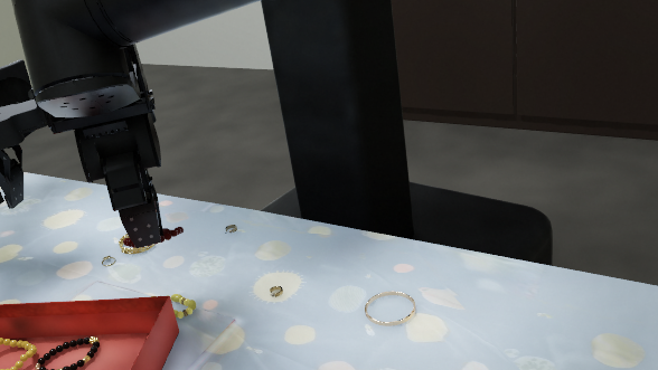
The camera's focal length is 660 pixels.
Find the distance between the black bead bracelet seen at (78, 342) and the camera.
0.775 metres.
Find the distance between the yellow-green bead bracelet seen at (190, 303) and the camera.
0.810 metres.
Find the distance between the point at (106, 359) and the camera.
0.752 metres.
Find the distance between the point at (122, 309) and the camera.
0.772 metres.
Find the distance between the point at (130, 10) and the camera.
0.510 metres.
